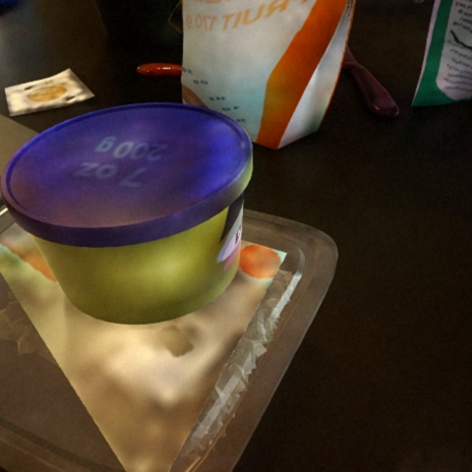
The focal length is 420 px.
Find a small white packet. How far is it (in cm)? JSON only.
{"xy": [41, 97], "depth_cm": 47.4}
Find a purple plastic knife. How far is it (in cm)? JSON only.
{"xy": [370, 90], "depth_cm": 39.9}
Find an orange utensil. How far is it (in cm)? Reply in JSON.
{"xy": [148, 70], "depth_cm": 48.7}
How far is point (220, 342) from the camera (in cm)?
17.0
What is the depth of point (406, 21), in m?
0.526
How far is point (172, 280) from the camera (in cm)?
15.8
